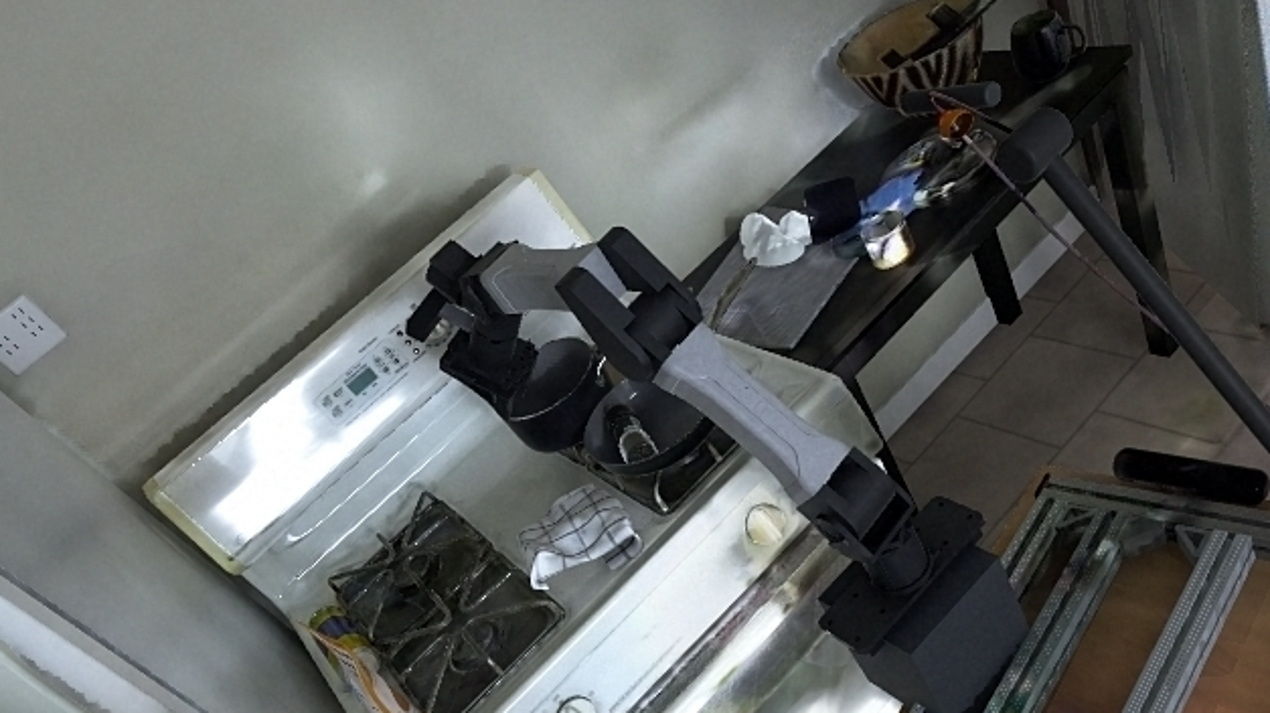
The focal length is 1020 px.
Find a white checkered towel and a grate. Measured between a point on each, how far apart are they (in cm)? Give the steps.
White checkered towel: pixel (604, 525), depth ≈ 127.9 cm
Grate: pixel (543, 637), depth ≈ 126.4 cm
Difference in the image plane ≈ 15.7 cm
Depth difference = 127.9 - 126.4 = 1.5 cm
Distance = √(difference in the image plane² + depth difference²) = √(15.7² + 1.5²) = 15.8 cm
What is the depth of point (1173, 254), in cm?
256.0
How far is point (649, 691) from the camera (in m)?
1.314
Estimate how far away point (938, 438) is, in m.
2.509
